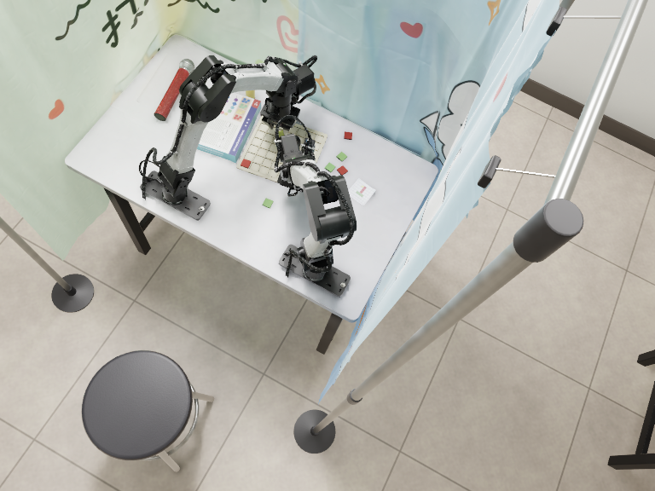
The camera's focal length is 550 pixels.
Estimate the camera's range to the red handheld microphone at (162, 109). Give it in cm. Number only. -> 167
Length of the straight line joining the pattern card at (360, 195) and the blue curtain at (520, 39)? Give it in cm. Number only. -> 92
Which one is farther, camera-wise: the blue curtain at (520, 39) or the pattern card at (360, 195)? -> pattern card
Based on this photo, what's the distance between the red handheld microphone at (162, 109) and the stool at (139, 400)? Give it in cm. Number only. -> 87
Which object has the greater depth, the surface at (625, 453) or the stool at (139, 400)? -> surface at (625, 453)
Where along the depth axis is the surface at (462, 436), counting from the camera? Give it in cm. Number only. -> 217
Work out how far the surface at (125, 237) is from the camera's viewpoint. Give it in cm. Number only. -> 233
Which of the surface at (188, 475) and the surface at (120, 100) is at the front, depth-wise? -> surface at (120, 100)
